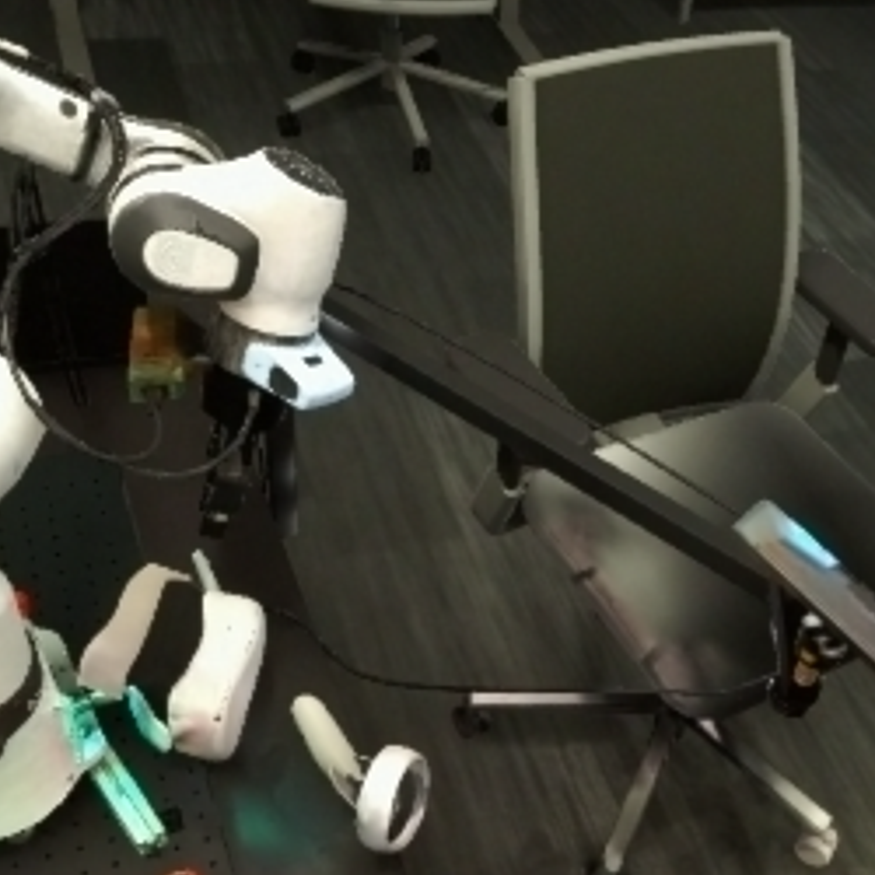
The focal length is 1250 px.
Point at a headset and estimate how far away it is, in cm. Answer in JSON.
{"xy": [190, 691], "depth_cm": 111.0}
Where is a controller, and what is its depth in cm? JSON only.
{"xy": [334, 754], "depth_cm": 115.6}
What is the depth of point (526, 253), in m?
1.55
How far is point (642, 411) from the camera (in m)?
1.92
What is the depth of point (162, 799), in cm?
113.1
